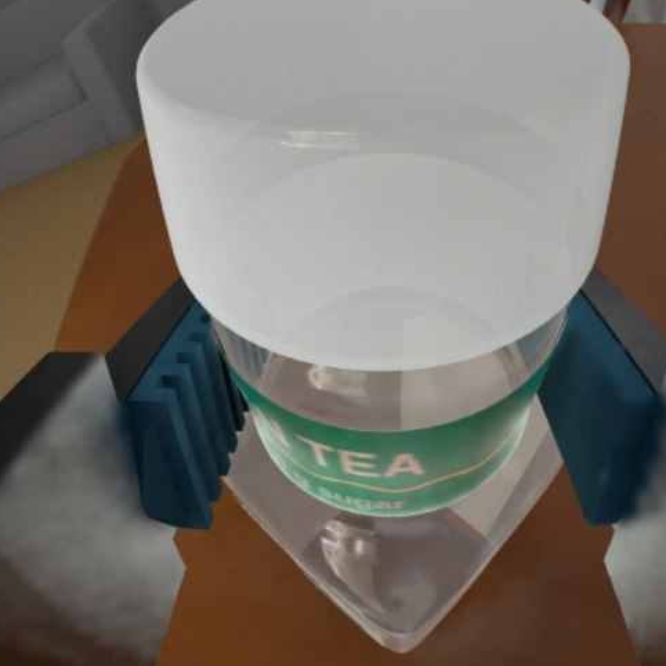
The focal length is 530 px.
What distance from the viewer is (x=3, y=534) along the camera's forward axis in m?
0.026

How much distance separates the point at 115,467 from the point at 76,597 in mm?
11

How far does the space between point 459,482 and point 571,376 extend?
0.81 inches

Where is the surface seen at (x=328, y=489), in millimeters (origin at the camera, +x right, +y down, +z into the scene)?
(-1, 20, 65)

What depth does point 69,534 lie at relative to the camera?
0.107 feet

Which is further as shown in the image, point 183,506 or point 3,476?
point 183,506

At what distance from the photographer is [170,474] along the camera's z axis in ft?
0.154

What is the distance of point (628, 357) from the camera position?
4.3 centimetres

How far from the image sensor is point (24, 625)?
0.026m

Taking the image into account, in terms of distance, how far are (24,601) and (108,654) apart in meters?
0.012

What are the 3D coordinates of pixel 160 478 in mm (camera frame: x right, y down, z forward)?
(-16, 13, 46)

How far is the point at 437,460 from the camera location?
0.178ft

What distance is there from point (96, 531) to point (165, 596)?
15mm

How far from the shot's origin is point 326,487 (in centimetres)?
6.5

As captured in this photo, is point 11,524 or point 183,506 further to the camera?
point 183,506

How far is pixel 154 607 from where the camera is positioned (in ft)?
0.143

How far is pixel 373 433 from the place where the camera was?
1.87 inches

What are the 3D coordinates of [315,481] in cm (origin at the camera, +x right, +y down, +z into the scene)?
(-0.2, 1.9, 6.5)

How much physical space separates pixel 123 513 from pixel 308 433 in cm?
2.0

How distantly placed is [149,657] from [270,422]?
0.091 ft
